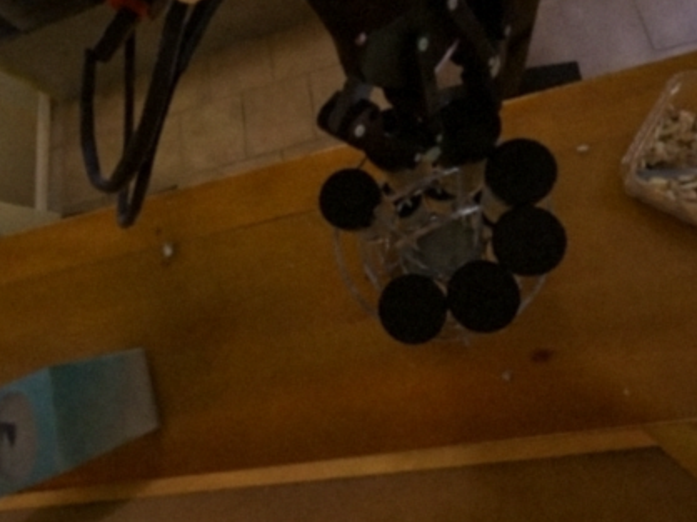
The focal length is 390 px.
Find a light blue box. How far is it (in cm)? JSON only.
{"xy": [37, 406], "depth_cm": 41.2}
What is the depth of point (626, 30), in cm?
136.6
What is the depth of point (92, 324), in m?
0.573
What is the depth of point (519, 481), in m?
0.346
